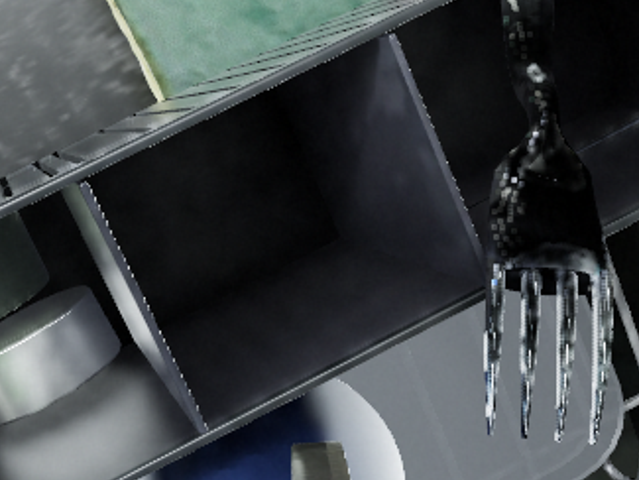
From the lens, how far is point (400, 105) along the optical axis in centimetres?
24.2

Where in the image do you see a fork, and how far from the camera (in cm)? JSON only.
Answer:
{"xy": [533, 252], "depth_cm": 23.5}

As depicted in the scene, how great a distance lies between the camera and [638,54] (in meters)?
0.34

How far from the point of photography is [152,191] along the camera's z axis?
12.73 inches

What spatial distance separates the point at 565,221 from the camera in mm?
243

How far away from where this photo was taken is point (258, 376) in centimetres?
25.0

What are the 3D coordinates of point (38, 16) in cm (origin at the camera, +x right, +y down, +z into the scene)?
(-8.8, -7.0, 36.6)

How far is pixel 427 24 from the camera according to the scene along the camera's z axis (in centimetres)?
34.1

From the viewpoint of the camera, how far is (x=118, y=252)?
0.22 m

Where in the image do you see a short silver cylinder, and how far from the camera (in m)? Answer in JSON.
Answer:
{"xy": [20, 372], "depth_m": 0.277}

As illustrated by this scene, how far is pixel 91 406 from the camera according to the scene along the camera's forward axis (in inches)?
11.11
